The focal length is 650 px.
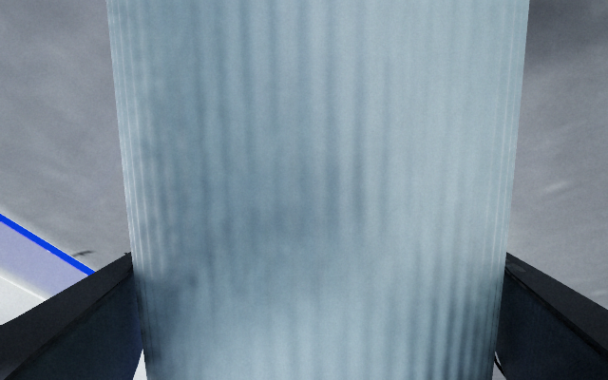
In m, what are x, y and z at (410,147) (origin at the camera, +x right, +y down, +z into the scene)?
(0.015, -0.006, 0.092)

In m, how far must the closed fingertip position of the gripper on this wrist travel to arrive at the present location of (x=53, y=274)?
0.250

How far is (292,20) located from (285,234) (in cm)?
3.0

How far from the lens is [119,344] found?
0.371 ft

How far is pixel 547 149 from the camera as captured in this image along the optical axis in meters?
0.239

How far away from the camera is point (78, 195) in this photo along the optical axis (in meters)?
0.261

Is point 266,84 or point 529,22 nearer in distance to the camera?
point 266,84

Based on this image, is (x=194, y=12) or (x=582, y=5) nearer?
(x=194, y=12)

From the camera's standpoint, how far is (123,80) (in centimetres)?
10.9

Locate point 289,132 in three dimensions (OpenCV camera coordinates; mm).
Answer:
(-2, -8, 90)

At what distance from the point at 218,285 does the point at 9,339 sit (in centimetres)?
3.0

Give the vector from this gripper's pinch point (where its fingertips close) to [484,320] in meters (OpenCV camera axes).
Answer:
(0.027, 0.004, -0.033)

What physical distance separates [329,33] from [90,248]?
236mm

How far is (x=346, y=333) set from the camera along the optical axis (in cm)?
9.3

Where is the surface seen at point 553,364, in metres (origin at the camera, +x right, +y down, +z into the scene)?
(0.040, 0.028, 0.103)

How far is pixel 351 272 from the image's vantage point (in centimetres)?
9.2

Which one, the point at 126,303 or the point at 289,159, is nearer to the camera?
the point at 289,159

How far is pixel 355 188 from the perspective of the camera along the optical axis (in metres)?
0.091

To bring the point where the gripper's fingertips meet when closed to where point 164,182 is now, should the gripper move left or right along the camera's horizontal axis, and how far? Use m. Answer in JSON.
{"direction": "left", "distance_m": 0.024}

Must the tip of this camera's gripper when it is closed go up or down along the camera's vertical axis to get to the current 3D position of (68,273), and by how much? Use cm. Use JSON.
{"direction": "down", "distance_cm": 2.8}

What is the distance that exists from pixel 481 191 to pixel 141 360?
0.357m

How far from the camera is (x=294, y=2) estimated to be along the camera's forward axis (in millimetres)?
89

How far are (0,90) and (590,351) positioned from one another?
0.625ft

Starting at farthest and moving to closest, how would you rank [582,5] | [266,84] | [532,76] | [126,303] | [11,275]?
[11,275]
[532,76]
[582,5]
[126,303]
[266,84]

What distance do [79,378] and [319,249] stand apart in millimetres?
43

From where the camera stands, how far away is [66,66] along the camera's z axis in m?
0.202

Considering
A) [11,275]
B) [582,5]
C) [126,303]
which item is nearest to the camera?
[126,303]
